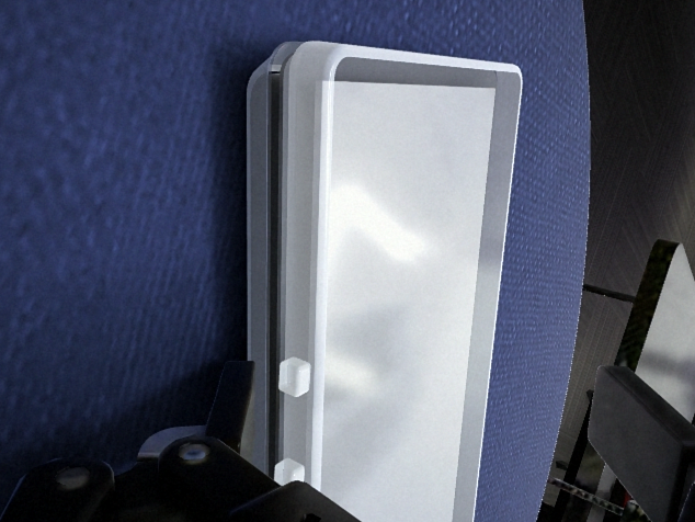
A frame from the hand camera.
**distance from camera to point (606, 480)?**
Roughly 17.6 inches.

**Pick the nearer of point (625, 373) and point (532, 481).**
Point (625, 373).

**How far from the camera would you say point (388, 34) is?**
Roughly 6.9 inches.

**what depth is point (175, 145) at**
Roughly 5.2 inches.

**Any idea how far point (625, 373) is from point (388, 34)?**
Roughly 4.3 inches.

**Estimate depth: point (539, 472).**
Roughly 13.9 inches.

